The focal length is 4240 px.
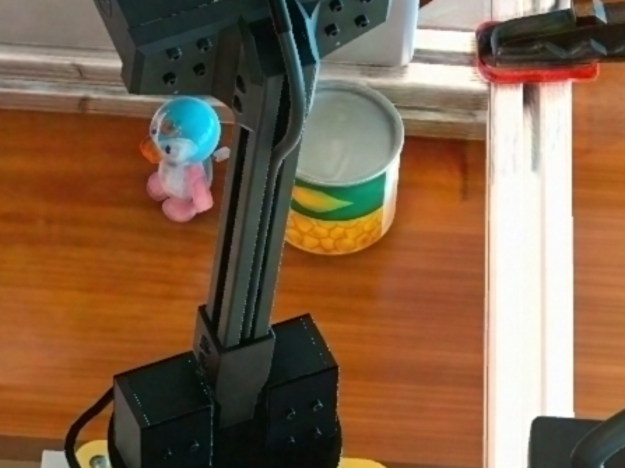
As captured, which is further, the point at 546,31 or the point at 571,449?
the point at 546,31

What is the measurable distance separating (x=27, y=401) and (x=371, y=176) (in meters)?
0.195

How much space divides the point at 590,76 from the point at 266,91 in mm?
542

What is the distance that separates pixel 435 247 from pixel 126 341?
16.1 cm

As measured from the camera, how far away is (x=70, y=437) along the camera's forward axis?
180.4 centimetres

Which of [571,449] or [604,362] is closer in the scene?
[571,449]

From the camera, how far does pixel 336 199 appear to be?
6.616 ft

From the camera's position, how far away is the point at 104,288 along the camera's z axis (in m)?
2.031

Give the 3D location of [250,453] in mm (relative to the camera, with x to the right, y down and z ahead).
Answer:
(-26, 93, 1797)

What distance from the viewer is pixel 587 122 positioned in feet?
6.928

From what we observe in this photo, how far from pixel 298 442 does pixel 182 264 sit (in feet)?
0.859

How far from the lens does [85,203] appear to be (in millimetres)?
2064

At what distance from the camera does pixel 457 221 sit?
6.780ft

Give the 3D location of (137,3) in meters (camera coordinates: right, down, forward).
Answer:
(-0.064, -0.085, 1.552)

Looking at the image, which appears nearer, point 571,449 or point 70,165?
point 571,449

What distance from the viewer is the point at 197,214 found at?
6.768 feet

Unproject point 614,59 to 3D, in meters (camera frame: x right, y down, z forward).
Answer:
(0.148, -0.086, 2.076)

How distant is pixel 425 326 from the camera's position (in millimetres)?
2024

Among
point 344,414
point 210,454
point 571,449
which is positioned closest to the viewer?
point 571,449

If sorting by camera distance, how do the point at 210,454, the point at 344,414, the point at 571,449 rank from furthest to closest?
the point at 344,414 → the point at 210,454 → the point at 571,449

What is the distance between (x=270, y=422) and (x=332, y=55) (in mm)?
337

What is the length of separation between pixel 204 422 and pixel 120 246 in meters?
0.302

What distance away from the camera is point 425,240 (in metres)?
2.058
